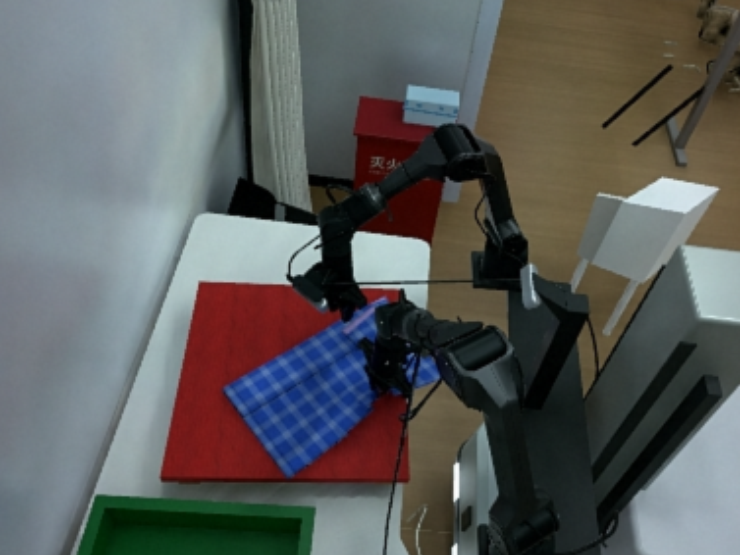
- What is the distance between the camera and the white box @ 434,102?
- 2.31 m
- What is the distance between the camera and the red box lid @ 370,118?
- 2.39 m
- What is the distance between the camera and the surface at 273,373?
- 1.45 m
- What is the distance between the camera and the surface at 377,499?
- 1.38 m
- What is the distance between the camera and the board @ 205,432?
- 1.37 m
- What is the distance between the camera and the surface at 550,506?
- 1.04 m
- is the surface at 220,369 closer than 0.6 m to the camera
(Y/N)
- N
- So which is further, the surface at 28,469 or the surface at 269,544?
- the surface at 269,544
